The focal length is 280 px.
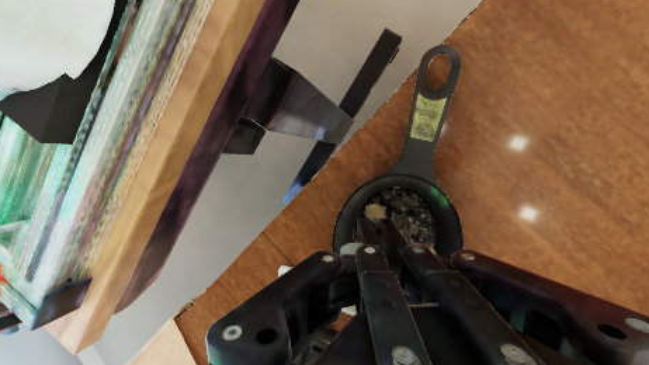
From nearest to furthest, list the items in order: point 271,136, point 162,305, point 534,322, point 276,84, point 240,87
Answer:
point 534,322 < point 240,87 < point 276,84 < point 271,136 < point 162,305

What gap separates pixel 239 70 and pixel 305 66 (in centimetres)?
81.1

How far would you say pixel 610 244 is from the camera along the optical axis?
0.189 m

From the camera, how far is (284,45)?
1.020 m

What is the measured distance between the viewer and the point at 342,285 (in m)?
0.112

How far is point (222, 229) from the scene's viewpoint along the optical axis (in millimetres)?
1142

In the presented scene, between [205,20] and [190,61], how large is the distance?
3.1cm

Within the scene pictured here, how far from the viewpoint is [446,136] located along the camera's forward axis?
0.680 feet

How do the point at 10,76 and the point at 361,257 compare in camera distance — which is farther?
the point at 10,76

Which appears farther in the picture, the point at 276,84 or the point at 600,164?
the point at 276,84

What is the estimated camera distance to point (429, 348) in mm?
73

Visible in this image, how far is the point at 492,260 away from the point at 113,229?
0.284 m

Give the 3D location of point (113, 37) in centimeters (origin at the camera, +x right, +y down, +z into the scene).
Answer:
(-13.5, -9.3, 18.0)

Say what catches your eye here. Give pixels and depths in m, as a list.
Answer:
- black measuring cup [415,160]: 0.176 m

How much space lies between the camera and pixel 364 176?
0.223 meters

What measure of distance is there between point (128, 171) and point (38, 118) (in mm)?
61

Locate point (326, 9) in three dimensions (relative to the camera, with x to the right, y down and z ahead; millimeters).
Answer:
(6, -590, 975)

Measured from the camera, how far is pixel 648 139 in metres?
0.180
